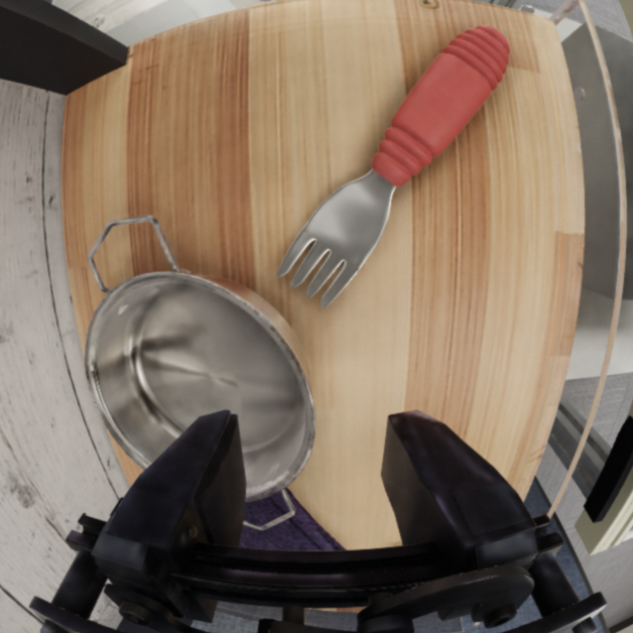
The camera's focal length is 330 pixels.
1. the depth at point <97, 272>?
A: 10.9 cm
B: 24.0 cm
A
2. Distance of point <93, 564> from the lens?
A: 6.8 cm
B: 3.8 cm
B
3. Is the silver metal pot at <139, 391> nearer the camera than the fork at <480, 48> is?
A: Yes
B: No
B
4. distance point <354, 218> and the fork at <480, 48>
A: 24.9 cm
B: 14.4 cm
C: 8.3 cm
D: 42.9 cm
C
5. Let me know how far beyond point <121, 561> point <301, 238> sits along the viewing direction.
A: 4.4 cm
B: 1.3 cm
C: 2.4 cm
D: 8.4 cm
D
